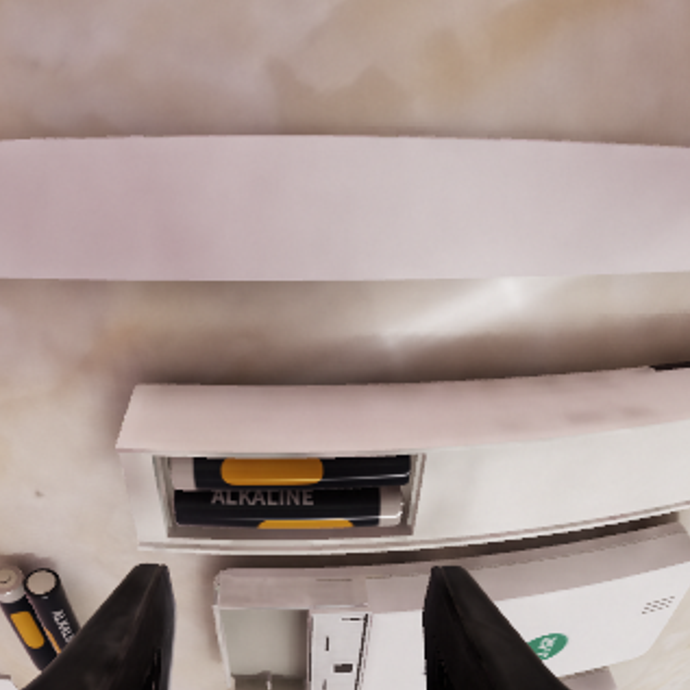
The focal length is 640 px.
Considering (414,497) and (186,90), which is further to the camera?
(414,497)

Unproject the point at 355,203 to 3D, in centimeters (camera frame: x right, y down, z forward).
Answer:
(0.2, -2.4, 10.5)

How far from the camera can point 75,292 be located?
0.11m

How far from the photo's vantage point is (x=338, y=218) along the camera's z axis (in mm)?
106

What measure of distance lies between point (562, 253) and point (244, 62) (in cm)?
6.7

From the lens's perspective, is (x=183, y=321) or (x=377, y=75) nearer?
(x=377, y=75)

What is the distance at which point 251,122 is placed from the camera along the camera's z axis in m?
0.10

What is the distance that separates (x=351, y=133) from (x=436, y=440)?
55 mm

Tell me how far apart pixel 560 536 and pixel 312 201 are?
0.379 feet

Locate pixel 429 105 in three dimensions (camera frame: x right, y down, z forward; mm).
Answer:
(14, -39, 100)

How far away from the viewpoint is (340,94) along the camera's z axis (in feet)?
0.32

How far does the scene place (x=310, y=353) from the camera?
123 millimetres

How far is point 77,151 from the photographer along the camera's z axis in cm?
9.5

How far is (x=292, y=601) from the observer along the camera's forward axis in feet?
0.48

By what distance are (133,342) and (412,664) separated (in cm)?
11.2

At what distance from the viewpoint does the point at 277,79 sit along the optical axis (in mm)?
95

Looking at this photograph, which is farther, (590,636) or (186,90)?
(590,636)
